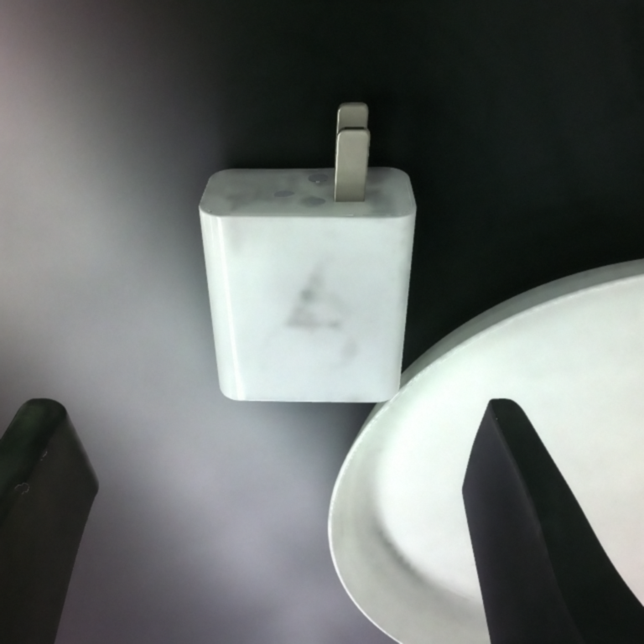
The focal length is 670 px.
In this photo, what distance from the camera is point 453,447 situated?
0.675 feet

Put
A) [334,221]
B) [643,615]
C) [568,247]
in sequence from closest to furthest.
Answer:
[643,615] < [334,221] < [568,247]

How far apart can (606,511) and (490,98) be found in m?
0.146

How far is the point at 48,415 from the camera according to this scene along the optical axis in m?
0.099

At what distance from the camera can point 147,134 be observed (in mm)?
154

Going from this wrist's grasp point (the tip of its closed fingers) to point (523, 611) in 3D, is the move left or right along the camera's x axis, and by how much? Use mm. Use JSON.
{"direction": "right", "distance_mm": 35}

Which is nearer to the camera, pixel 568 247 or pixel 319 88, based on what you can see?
pixel 319 88

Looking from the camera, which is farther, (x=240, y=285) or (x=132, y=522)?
(x=132, y=522)

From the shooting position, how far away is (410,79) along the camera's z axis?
14.6cm

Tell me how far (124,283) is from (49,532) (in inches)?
3.62

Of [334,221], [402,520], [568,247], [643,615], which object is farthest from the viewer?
[402,520]

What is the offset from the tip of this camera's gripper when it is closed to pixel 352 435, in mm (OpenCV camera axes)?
(18, 16, 100)

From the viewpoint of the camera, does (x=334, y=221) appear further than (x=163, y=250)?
No

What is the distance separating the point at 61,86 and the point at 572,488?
0.187 m

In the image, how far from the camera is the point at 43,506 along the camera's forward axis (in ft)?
0.310

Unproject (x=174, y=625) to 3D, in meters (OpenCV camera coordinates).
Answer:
(-0.060, 0.124, 0.273)

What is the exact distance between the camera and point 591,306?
0.175 meters

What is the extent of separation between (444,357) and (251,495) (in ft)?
0.321

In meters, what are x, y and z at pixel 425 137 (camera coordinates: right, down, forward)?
(0.024, -0.043, 0.153)

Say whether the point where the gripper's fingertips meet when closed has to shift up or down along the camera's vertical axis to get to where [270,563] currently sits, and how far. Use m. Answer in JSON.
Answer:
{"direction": "down", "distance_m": 0.071}

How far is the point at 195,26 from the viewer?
0.141 metres

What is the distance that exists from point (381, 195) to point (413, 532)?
5.27 inches

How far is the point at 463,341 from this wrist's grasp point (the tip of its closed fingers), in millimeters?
68

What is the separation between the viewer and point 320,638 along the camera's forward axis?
276 mm

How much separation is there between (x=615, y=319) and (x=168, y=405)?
0.130 metres

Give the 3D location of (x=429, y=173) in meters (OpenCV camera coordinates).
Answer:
(0.026, -0.035, 0.158)

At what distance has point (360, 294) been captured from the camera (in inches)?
5.70
